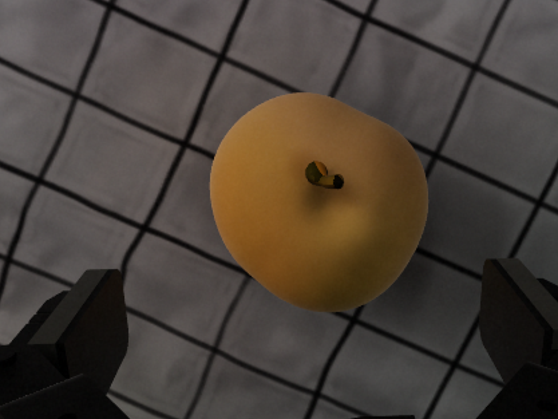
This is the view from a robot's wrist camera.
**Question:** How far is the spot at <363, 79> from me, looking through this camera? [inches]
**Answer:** 10.0 inches

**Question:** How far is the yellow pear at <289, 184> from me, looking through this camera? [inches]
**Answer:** 7.4 inches

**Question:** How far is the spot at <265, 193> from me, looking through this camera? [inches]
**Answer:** 7.5 inches

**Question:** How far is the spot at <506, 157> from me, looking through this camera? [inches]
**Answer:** 10.0 inches

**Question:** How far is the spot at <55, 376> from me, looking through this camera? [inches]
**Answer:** 3.9 inches

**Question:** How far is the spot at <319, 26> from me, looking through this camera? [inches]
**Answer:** 9.9 inches

